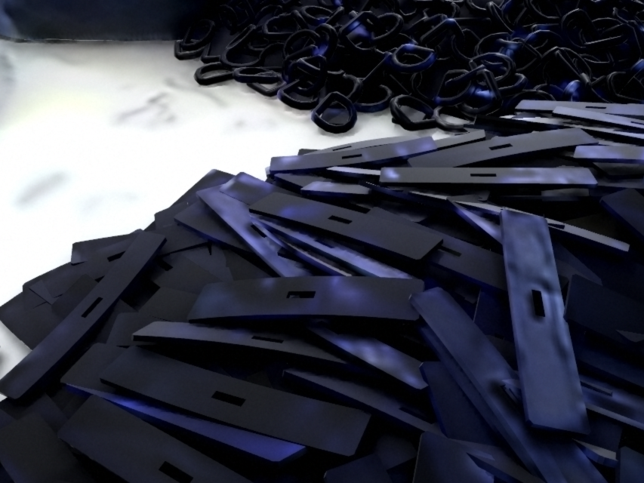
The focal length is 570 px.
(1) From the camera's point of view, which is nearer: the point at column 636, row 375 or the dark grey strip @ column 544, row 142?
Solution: the point at column 636, row 375
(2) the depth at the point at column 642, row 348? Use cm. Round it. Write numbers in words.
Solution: nineteen centimetres
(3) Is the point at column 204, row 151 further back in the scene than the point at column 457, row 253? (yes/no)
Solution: yes
